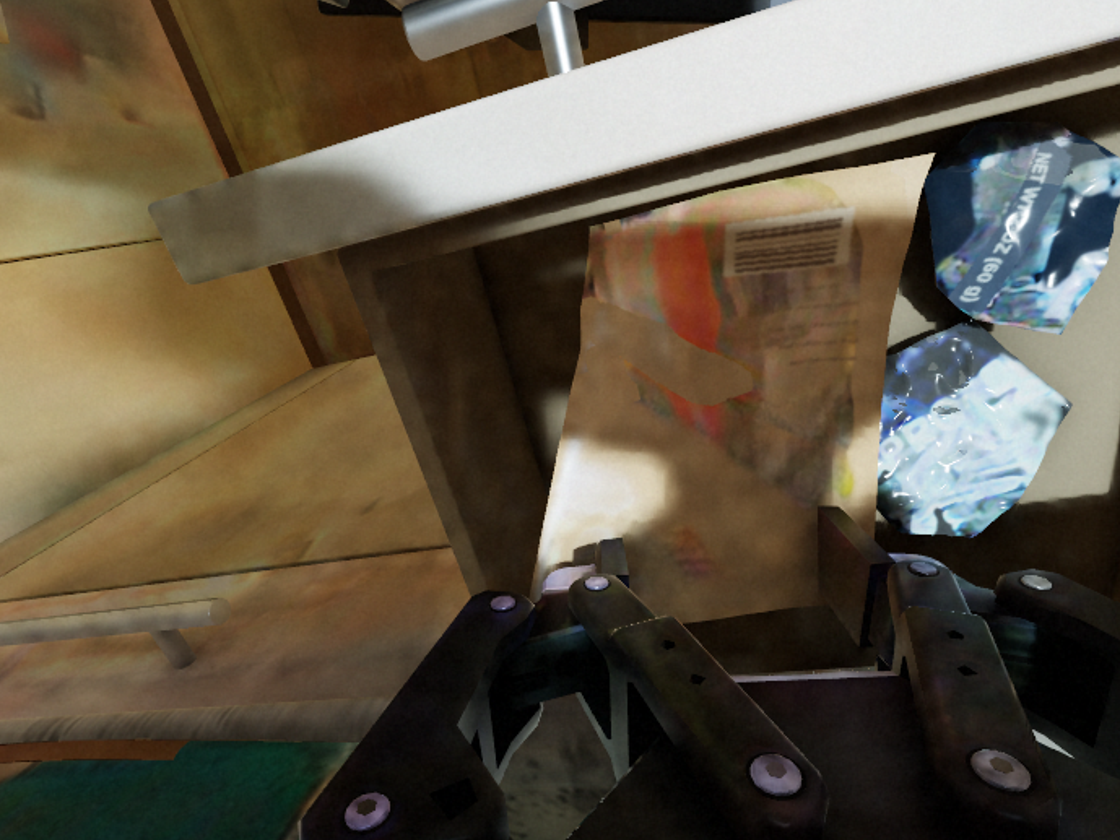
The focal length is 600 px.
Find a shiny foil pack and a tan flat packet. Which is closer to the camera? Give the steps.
Shiny foil pack: at (940, 480), depth ~ 20.5 cm
Tan flat packet: at (688, 304), depth ~ 14.2 cm
Compare the depths: 14.2 < 20.5
Closer to the camera: tan flat packet
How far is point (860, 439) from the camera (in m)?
0.156
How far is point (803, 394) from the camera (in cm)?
15.2
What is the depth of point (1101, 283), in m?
0.201
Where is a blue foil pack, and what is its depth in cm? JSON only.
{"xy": [1016, 194], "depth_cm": 16.8}
